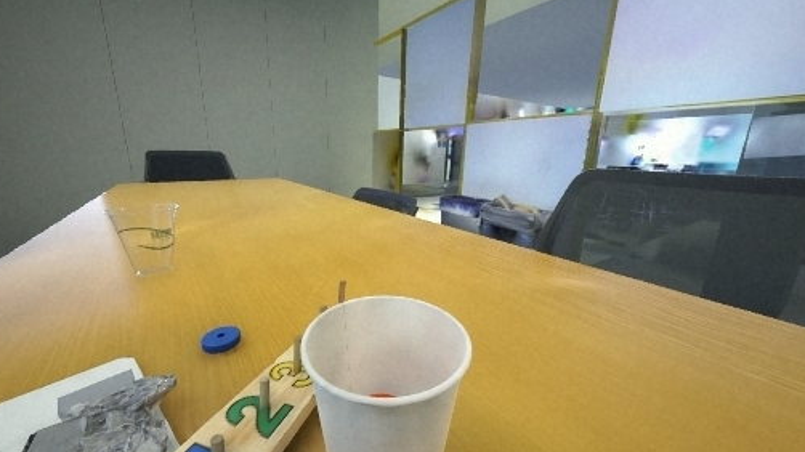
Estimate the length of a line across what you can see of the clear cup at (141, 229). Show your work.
True size ≈ 12.7 cm
Endpoints: (141, 203), (141, 276)
Size in the image = 276 - 203 = 73 px
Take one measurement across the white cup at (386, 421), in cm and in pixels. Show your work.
True size ≈ 6.6 cm
Endpoints: (317, 403), (447, 437)
Size in the image = sqrt((447 - 317)^2 + (437 - 403)^2) = 134 px
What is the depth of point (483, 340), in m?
0.336
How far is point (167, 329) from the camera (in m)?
0.347
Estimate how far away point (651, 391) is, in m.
0.266
